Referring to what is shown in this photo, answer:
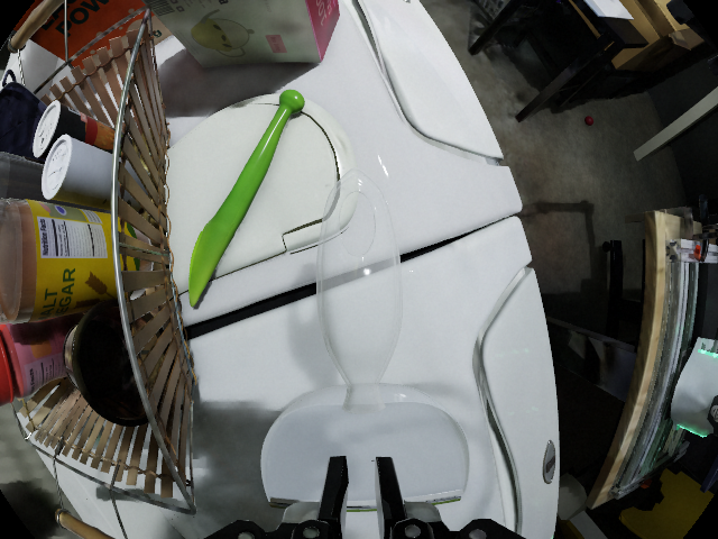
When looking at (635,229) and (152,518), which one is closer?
(152,518)

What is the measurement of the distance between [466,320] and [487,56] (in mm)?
1489

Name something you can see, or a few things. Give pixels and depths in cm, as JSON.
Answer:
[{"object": "dustpan", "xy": [413, 427], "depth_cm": 21.8}, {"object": "green plastic utensil", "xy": [237, 208], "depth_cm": 18.5}, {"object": "basket", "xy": [157, 140], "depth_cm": 16.7}, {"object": "white canister", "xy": [77, 172], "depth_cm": 10.7}, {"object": "black wooden stool", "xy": [562, 76], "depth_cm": 72.4}]

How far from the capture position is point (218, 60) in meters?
0.19

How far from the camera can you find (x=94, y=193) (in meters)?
0.13

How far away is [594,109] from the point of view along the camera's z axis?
1.07 m

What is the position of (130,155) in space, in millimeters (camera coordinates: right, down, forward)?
(-129, -64, 119)

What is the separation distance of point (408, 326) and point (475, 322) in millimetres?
62

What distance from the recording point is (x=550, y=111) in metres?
1.08

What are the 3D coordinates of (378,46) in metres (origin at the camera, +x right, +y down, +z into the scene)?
(0.019, -0.212, 0.220)

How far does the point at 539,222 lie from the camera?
3.632ft

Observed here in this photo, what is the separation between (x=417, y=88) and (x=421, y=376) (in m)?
0.25

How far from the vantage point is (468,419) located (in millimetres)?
223

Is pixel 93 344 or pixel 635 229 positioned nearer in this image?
pixel 93 344

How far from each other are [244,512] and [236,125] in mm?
388

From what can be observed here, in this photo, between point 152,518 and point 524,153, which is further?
point 524,153

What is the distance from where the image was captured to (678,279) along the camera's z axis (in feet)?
0.89

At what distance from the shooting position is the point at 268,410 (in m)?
0.22
